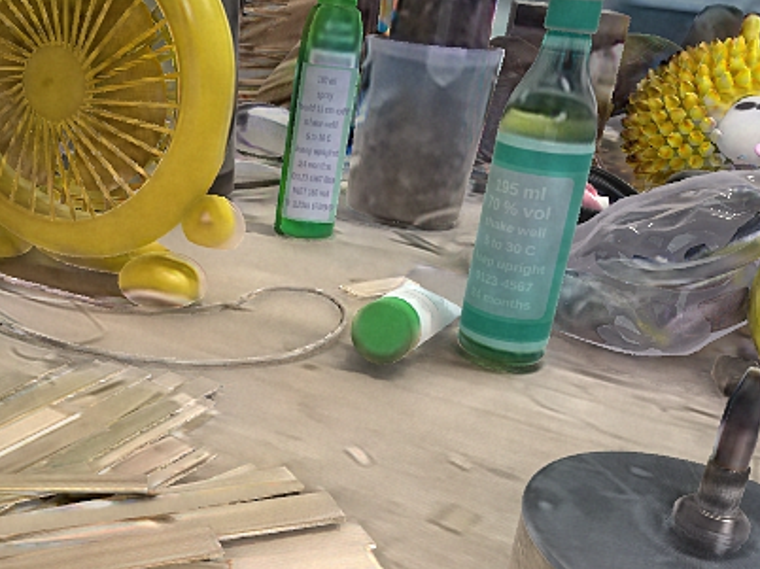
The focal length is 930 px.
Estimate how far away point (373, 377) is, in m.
0.479
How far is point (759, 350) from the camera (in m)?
0.479
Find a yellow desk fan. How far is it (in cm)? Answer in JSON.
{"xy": [46, 29], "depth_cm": 53.5}
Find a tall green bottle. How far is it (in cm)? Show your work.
Pixel: (560, 135)
Endpoints: (499, 364), (569, 32)
Size in pixels = √((569 - 499)² + (364 - 32)²) = 339 px
True size ≈ 17.3 cm
Depth = focal length · true size / size in pixels = 930 · 17.3 / 339 = 47.5 cm
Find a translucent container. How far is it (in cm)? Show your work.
Pixel: (428, 123)
Endpoints: (413, 224), (434, 45)
Size in pixels = √((434 - 413)² + (224 - 45)²) = 180 px
True size ≈ 13.8 cm
Depth = focal length · true size / size in pixels = 930 · 13.8 / 180 = 71.3 cm
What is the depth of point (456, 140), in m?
0.717
